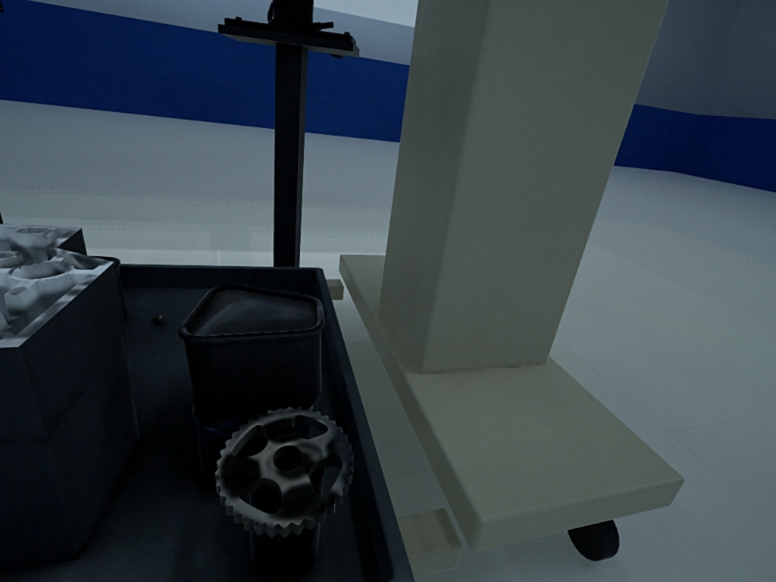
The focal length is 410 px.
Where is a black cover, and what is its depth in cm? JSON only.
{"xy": [220, 342], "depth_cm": 32.3}
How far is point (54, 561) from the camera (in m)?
0.300
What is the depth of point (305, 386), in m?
0.365
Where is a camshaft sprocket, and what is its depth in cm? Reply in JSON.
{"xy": [238, 481], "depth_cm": 26.5}
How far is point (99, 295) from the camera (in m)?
0.324
